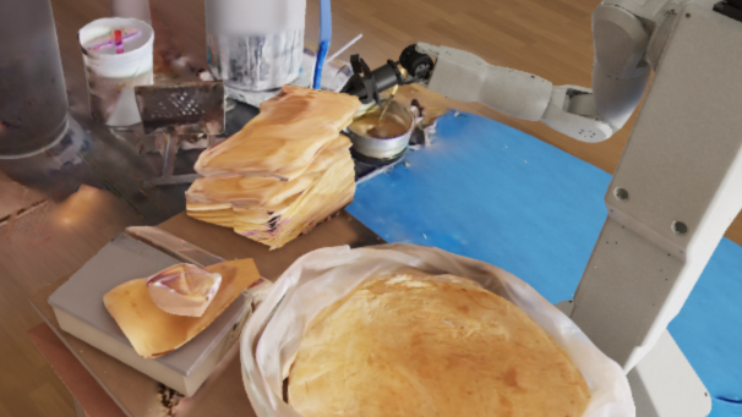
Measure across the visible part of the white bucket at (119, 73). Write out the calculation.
Physical size ≈ 46.8 cm
Edge pixels: (115, 17), (115, 125)
Size in pixels = 125 - 17 = 108 px
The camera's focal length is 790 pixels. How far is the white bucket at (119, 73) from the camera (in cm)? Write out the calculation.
Distance from the camera = focal length × physical size / size in pixels = 790 × 46.8 / 108 = 342.3 cm
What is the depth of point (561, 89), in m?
1.84
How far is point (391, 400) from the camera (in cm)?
149.3
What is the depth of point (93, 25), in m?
3.38
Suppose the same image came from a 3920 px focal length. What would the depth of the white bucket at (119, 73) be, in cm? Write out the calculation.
Distance from the camera = focal length × physical size / size in pixels = 3920 × 46.8 / 108 = 1698.7 cm
